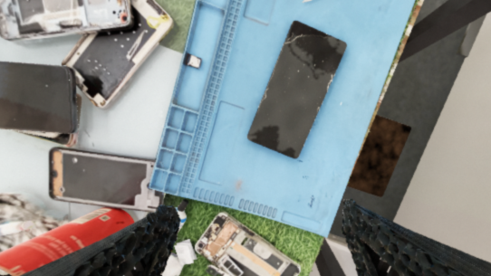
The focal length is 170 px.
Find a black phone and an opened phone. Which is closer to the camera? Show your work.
Black phone: pixel (284, 115), depth ≈ 22.2 cm
Opened phone: pixel (247, 248), depth ≈ 25.1 cm
Comparison: 22.2 < 25.1
Answer: black phone
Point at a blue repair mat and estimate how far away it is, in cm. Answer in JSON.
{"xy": [227, 97], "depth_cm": 22.4}
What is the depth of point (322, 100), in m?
0.220
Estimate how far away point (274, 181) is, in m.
0.241
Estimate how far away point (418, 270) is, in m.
0.052
